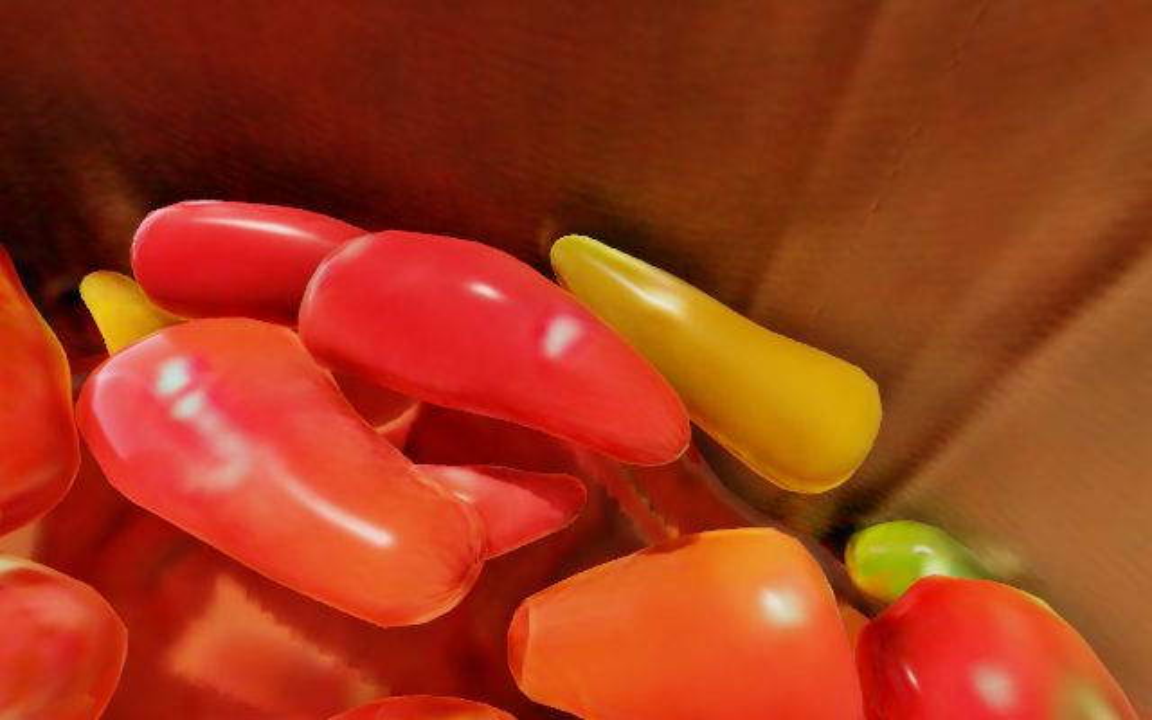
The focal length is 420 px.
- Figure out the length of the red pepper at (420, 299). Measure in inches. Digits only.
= 2.7
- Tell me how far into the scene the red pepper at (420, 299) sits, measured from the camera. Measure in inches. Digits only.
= 2.9
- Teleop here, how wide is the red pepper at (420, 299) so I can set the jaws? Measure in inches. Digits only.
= 1.1
